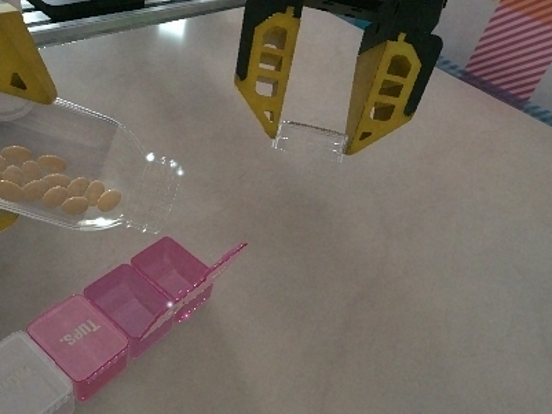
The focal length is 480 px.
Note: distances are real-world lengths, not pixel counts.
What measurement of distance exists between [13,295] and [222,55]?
324 mm

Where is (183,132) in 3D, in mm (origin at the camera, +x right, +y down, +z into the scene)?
(-73, -59, 375)

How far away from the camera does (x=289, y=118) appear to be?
1.389 ft

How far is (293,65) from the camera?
0.503 meters

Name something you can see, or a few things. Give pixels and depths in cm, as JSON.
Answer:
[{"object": "clear bottle", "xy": [29, 143], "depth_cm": 17.3}]

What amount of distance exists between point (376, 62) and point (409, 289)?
14.7 centimetres

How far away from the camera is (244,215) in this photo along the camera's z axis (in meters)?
0.322

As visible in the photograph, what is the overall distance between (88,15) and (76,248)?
0.322 metres

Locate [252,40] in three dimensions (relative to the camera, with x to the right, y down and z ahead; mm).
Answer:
(-11, -77, 219)

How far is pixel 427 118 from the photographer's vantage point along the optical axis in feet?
1.568

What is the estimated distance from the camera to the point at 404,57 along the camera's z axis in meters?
0.226

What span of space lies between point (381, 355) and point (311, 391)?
48 mm

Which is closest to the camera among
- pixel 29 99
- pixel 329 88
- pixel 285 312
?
pixel 29 99

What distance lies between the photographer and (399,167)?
0.404 m

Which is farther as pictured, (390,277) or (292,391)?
(390,277)

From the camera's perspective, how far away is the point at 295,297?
28.1cm

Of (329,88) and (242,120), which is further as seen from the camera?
(329,88)

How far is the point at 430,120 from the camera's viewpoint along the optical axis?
1.565 ft
